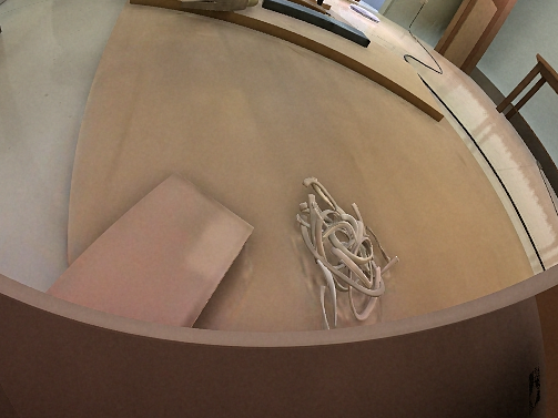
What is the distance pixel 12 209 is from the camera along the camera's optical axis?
0.340 feet

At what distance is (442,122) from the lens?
412mm

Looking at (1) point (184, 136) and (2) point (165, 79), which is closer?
(1) point (184, 136)

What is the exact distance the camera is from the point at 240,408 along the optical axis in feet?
0.274

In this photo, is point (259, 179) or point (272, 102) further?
point (272, 102)

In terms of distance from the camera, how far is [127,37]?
0.706ft

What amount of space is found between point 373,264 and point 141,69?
26.2cm

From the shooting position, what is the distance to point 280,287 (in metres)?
0.139

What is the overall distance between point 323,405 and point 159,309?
88mm

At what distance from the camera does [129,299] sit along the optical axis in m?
0.092

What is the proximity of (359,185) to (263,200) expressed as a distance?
0.298 ft

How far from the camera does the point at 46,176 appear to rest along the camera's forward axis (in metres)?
0.125

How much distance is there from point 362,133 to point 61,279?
0.916 feet

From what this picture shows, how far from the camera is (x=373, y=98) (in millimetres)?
323

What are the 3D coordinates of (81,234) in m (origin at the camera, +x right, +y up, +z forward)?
(-0.109, -0.014, 0.110)

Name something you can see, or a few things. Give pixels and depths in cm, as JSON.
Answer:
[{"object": "dark rectangular block", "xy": [300, 14], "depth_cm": 36.3}, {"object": "wooden board", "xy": [366, 62], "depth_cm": 35.7}]

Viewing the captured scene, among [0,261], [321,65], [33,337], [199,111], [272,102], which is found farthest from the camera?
[321,65]

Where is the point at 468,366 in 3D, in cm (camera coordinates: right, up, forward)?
(14.7, -12.2, 13.0)
